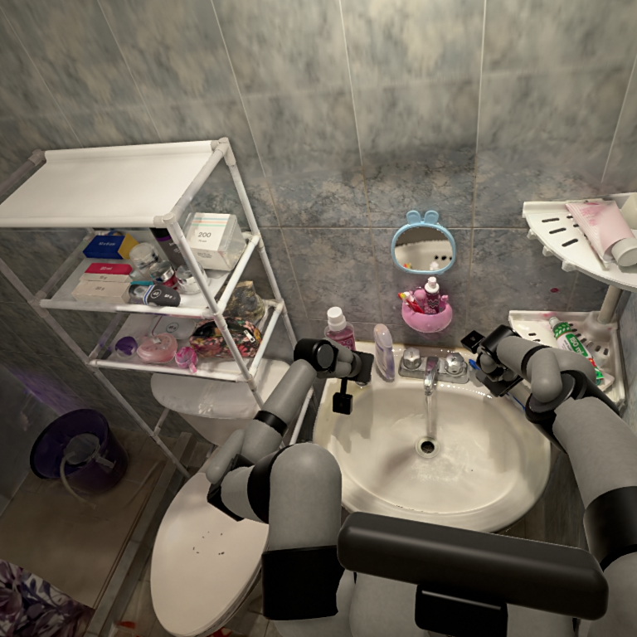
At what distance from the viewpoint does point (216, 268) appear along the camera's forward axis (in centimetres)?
101.1

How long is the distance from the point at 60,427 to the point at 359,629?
1.987 m

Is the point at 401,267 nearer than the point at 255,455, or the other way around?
the point at 255,455

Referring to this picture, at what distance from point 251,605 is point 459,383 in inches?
44.44

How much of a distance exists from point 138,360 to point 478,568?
1.037 m

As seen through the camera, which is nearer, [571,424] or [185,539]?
[571,424]

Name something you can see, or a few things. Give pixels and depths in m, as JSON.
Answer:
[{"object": "pink wall toothbrush holder", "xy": [413, 317], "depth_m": 1.082}, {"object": "pink cream tube", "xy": [612, 224], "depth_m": 0.730}, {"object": "white rack", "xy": [70, 187], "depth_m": 0.923}, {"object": "purple bucket", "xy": [86, 446], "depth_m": 1.959}, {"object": "chrome faucet", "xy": [430, 371], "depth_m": 1.090}]

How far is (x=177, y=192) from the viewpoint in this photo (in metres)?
0.831

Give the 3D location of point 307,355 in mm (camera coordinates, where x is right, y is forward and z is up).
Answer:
(-21, 891, -70)

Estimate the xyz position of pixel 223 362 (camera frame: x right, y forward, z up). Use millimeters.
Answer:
(-228, 1133, -105)

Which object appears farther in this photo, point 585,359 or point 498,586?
point 585,359

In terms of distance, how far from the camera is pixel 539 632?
399mm

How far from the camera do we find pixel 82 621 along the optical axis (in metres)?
1.625

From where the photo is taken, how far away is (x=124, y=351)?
1.187 metres

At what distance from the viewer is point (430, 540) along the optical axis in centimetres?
33.3

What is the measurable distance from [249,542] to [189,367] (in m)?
0.618

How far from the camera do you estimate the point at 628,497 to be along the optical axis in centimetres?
38.5

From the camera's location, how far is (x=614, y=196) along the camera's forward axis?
783mm
